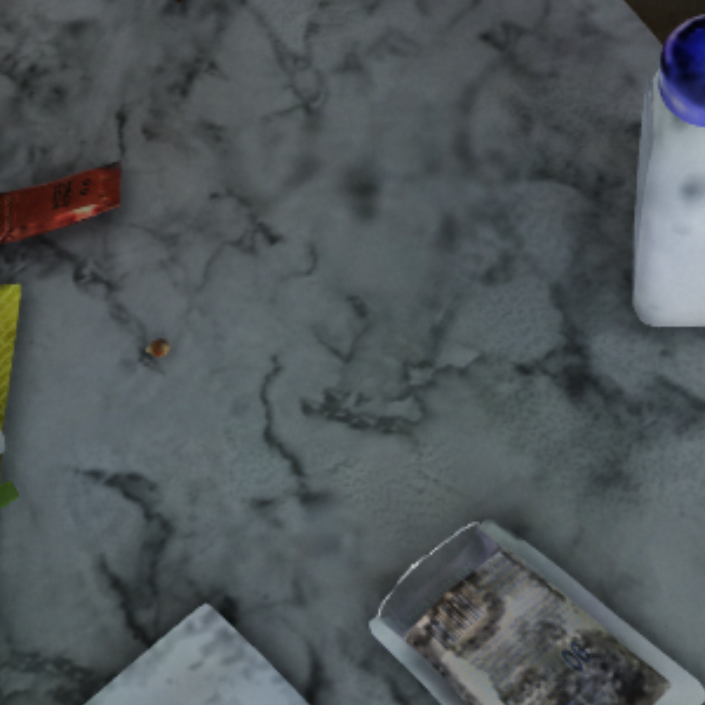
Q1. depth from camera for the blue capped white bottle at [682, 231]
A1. 0.48 metres

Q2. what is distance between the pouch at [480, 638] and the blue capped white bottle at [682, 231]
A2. 0.17 metres

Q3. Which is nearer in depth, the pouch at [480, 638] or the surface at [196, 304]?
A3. the pouch at [480, 638]

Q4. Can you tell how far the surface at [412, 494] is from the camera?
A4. 0.53 metres

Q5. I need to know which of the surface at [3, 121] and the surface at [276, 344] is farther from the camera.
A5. the surface at [3, 121]

